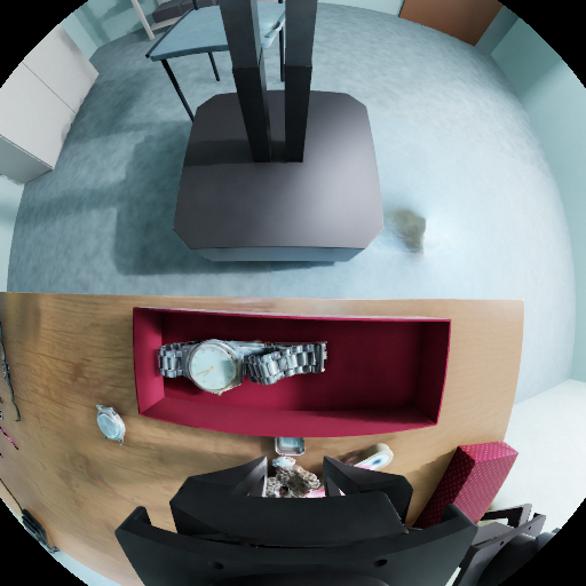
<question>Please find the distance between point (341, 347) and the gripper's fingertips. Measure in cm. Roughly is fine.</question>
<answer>8</answer>
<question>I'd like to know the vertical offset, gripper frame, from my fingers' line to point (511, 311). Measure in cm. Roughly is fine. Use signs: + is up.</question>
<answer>9</answer>
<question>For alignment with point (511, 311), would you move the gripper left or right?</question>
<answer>right</answer>
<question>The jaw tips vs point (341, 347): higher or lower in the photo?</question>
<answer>lower</answer>
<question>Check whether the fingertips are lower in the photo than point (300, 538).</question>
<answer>no</answer>
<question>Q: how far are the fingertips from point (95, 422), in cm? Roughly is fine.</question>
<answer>17</answer>
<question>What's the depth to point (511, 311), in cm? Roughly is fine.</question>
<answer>15</answer>
